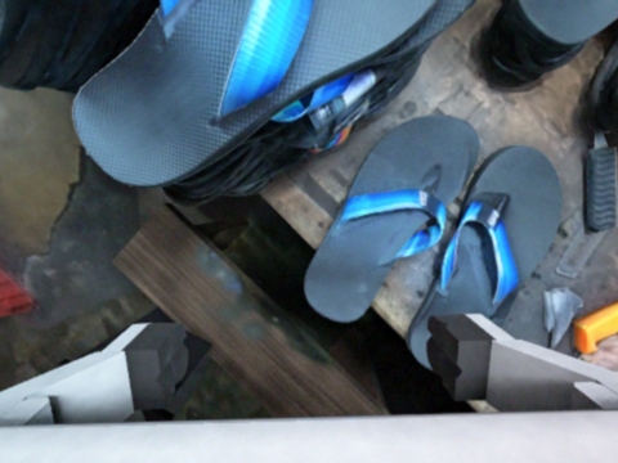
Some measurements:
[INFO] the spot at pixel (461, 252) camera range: 0.342 meters
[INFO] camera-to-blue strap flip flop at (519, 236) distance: 0.340 meters
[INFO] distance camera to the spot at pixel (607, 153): 0.321 meters
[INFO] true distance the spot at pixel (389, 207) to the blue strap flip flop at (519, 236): 0.160 meters
